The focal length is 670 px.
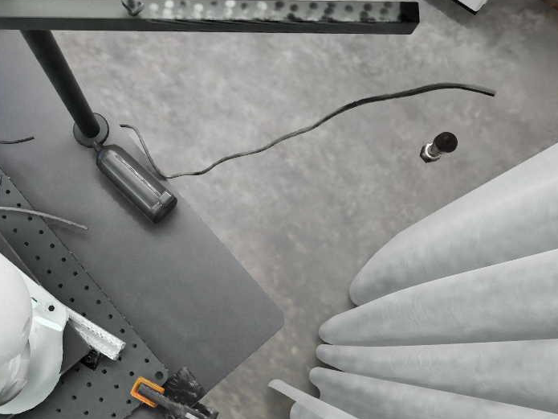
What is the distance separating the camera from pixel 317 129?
5.929 ft

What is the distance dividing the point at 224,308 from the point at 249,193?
0.879 m

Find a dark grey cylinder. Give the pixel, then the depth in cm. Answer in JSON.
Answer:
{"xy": [128, 170], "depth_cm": 88.3}

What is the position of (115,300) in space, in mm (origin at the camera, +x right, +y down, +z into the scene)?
(-222, 123, 885)

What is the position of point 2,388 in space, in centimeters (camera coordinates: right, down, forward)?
(-28.9, 18.8, 66.7)

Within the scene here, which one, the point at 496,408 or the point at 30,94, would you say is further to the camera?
the point at 30,94

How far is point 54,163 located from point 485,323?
59.7 centimetres

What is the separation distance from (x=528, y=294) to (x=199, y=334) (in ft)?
1.419

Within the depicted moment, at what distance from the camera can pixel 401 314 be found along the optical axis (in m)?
0.985

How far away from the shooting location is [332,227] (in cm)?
174.5

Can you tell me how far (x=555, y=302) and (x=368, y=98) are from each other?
0.733 ft

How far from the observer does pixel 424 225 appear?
138.4cm

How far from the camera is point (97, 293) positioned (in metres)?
0.870

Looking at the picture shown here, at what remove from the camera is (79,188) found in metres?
0.918

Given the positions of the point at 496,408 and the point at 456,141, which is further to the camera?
the point at 496,408

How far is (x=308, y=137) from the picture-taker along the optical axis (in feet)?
5.906

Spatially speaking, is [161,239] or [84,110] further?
[161,239]

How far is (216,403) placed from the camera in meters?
1.624
